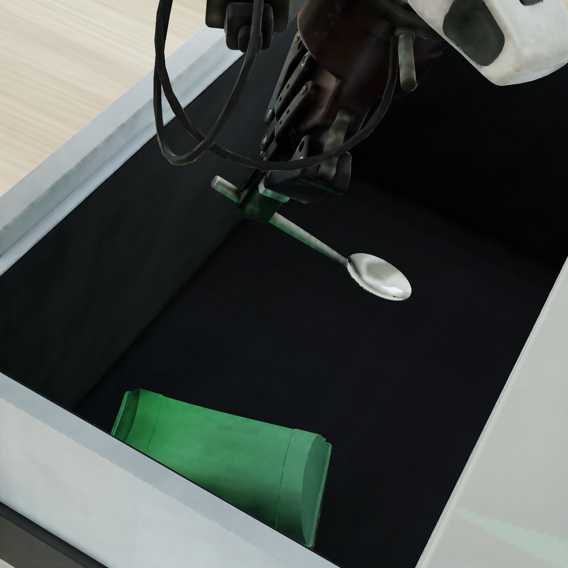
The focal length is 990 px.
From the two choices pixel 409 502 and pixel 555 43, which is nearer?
pixel 555 43

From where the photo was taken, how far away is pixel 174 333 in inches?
30.57

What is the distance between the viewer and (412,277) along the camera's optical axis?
852mm

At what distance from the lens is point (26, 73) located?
47.21 inches

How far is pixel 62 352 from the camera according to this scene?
2.150 ft

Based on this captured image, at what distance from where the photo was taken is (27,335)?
59.7 cm

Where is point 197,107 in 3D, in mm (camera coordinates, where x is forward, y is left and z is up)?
(671, 59, 119)

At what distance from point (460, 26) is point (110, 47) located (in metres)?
0.883

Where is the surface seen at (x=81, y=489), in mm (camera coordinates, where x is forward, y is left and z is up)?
(505, 103, -104)

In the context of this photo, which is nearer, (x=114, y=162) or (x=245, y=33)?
(x=245, y=33)

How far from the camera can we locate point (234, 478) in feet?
1.924

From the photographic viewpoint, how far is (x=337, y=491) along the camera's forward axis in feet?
2.304

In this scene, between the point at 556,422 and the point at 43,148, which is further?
the point at 43,148

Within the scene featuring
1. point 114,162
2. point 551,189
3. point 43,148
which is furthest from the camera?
point 43,148

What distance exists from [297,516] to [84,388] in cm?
21.3

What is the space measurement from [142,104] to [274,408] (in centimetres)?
25.2

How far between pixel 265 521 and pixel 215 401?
16.6cm

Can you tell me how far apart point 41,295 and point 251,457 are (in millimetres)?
158

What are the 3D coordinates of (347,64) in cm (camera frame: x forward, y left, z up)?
(49.4, -3.2, 10.9)

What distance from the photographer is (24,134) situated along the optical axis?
1128 millimetres

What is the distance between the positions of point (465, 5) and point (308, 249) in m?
0.431

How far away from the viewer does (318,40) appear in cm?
49.7

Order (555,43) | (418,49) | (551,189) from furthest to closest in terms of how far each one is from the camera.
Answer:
(551,189)
(418,49)
(555,43)
